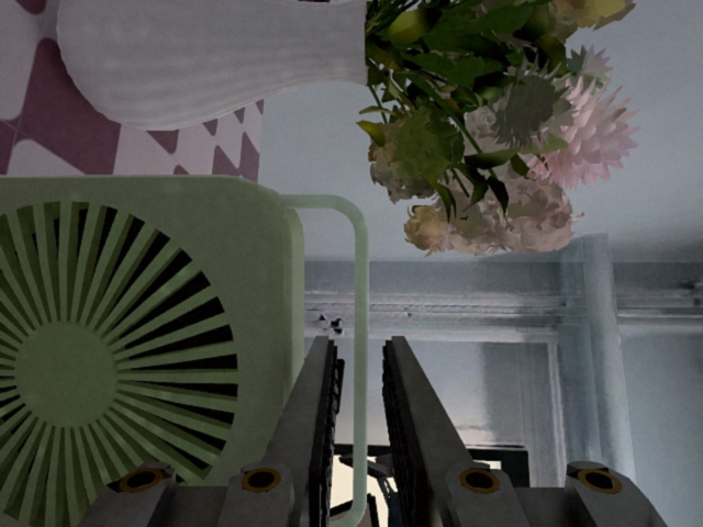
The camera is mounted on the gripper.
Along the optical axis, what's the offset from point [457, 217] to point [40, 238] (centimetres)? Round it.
approximately -18 cm
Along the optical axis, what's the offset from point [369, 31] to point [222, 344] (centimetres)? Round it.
approximately -15 cm
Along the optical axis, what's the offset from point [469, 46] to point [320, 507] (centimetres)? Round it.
approximately -15 cm
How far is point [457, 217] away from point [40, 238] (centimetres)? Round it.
approximately 25 cm
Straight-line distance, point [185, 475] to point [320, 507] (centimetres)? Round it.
approximately 9 cm
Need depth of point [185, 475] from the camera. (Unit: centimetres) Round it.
approximately 15 cm
